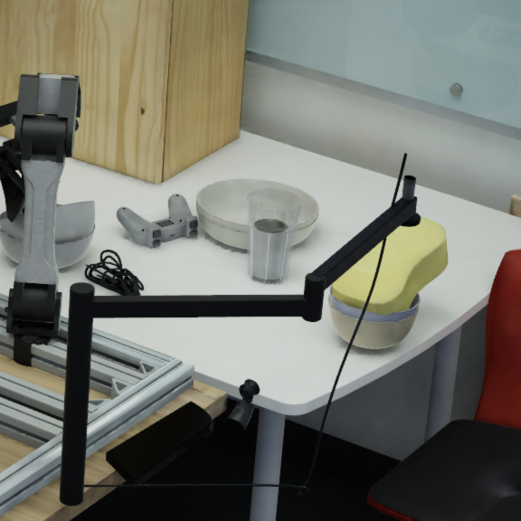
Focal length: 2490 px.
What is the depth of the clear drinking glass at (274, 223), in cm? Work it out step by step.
Actual size ≈ 16.6 cm
Endpoints: (274, 188), (274, 283)
Size in pixels = 283 - 188 = 95 px
Depth = focal length * actual size / size in pixels = 2490 * 16.6 / 95 = 435.1 cm
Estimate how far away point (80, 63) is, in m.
4.64
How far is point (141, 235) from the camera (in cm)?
439.3
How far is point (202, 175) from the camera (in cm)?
469.8
